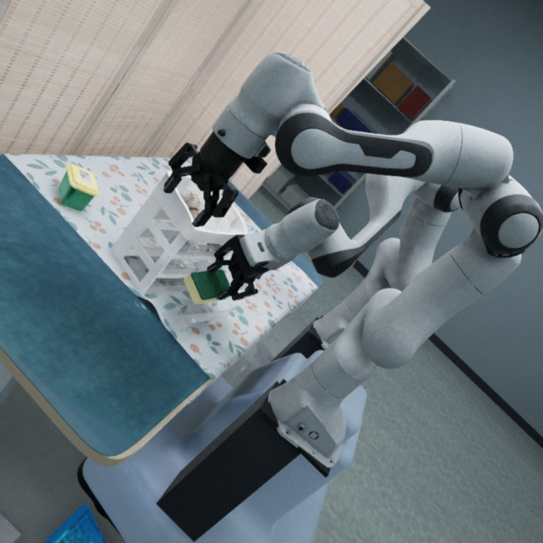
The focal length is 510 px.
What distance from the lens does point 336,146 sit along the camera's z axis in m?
0.79

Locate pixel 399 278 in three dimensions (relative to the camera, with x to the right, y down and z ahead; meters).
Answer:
(0.373, 0.020, 1.489)

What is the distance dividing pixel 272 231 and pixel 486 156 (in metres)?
0.43

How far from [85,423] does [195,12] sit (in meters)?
1.44

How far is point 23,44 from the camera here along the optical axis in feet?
4.37

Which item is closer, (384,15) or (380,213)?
(380,213)

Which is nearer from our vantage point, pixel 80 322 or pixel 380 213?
pixel 80 322

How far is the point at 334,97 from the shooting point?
200.6cm

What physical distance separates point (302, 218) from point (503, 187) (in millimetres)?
374

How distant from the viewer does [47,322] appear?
0.93 meters

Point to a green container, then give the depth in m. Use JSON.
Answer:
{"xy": [68, 192], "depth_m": 1.205}

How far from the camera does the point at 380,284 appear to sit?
1.60 m

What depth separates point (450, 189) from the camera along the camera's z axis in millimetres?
1260

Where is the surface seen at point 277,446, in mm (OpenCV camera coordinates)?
(14, 406, 1190)

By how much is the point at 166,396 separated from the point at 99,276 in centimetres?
31.9

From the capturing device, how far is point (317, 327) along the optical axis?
1.66m

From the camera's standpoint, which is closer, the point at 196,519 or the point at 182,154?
the point at 182,154

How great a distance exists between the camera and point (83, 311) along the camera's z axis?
101.6 centimetres
